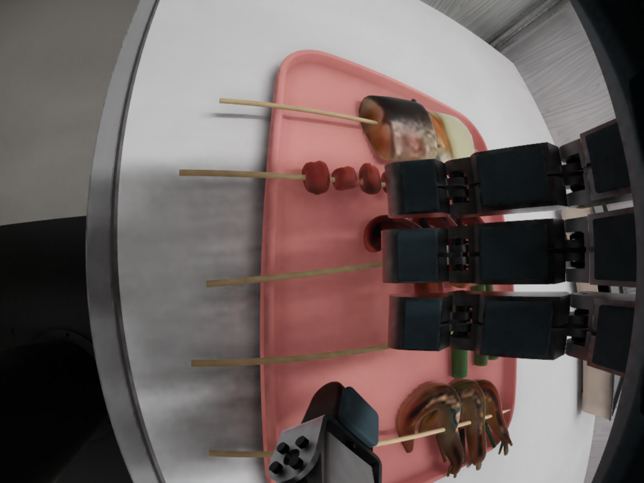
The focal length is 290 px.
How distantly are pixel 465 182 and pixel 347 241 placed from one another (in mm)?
73

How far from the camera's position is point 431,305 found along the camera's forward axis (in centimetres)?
11.5

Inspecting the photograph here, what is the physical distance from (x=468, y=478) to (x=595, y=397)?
1.019ft

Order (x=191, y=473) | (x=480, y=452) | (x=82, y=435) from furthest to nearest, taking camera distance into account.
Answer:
(x=82, y=435)
(x=480, y=452)
(x=191, y=473)

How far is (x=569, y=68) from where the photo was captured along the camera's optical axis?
0.375 m

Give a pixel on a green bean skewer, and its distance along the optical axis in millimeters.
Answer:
[299, 358], 123 millimeters

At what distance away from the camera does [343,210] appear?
0.169 meters

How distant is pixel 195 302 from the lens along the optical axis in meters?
0.126

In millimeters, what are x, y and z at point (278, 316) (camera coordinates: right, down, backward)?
(-21, 37, -138)

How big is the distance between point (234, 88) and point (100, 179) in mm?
100

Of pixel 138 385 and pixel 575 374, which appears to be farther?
pixel 575 374

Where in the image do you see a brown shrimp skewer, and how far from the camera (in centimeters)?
(447,399), 15.1 centimeters

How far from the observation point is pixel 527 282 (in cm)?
9.7

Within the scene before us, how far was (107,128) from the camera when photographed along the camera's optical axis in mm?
136

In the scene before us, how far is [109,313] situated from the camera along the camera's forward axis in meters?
0.118

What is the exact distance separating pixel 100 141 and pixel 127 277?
9.1 centimetres

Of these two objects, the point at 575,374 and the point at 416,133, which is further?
the point at 575,374

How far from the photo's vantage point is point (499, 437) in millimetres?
163

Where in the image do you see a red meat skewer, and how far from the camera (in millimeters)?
(312,182), 143 millimeters

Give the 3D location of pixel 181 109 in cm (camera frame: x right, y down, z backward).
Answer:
(-8.2, -7.7, -14.3)
